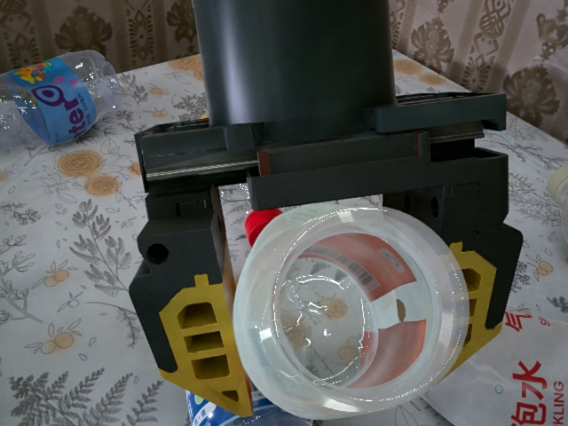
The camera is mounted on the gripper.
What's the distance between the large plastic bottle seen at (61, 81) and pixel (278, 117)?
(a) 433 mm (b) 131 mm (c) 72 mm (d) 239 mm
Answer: (a) 433 mm
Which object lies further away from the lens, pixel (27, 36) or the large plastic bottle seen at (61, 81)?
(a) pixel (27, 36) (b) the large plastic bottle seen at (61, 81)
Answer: (a) pixel (27, 36)
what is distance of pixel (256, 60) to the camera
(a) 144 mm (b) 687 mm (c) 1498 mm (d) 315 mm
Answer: (a) 144 mm
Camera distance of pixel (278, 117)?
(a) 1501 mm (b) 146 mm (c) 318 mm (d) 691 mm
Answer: (b) 146 mm
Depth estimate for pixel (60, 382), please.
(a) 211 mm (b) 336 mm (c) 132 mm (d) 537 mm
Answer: (b) 336 mm
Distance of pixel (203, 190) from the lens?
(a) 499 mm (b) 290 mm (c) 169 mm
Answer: (c) 169 mm
